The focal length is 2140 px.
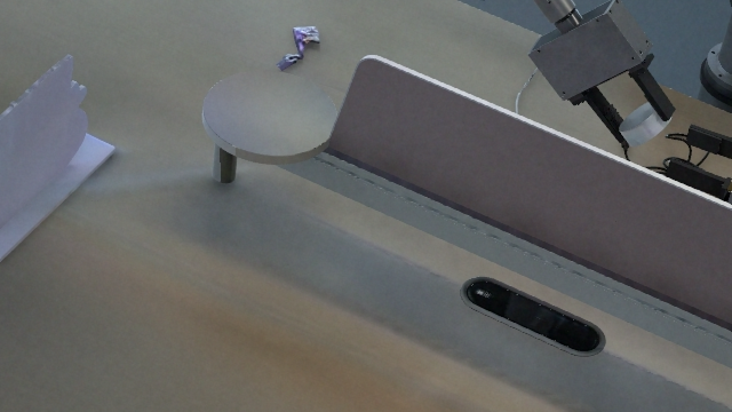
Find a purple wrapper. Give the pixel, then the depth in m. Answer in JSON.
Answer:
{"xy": [307, 32], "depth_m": 3.349}

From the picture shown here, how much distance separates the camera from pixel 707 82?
3465mm

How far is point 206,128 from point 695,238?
689mm

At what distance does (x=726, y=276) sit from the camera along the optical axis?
2741 millimetres

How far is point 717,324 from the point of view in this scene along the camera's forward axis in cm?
278.0

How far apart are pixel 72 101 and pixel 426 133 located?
507 mm

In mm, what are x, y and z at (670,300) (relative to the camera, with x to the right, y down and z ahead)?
(400, 124, 2804)

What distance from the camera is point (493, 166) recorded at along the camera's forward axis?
9.269 ft

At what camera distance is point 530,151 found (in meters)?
2.779

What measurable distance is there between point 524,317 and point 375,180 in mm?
278

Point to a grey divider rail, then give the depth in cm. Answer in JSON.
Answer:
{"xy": [714, 339], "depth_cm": 279.4}

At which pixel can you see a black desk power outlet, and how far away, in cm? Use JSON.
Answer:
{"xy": [522, 318], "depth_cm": 293.8}

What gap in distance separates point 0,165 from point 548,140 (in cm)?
73.0

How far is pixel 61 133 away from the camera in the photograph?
2.983 metres

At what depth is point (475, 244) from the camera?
9.523ft

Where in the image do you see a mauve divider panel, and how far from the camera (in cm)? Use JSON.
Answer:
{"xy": [412, 139], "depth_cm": 286.7}

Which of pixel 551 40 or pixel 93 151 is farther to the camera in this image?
pixel 93 151

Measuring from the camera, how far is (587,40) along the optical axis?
2.818m

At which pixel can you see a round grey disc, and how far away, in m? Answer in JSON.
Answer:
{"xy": [271, 128], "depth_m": 2.937}

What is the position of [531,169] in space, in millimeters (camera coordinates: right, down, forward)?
(216, -47, 2797)

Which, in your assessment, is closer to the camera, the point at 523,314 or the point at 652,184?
the point at 652,184
